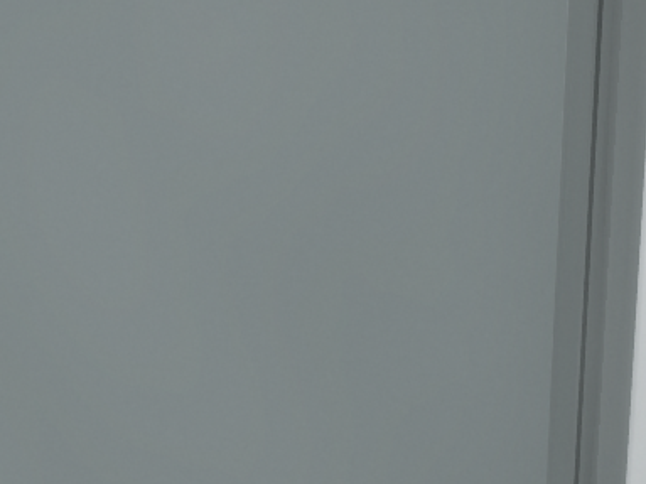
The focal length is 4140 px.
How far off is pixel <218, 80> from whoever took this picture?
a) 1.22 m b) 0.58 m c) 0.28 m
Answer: a
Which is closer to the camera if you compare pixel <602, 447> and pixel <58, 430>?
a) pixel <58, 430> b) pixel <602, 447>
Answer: b
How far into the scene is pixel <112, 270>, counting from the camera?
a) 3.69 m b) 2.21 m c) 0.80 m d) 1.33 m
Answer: d
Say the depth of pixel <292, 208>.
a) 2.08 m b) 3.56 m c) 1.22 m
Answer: c
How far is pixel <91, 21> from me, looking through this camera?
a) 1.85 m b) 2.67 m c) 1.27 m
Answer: c
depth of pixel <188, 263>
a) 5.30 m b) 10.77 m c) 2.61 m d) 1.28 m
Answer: d
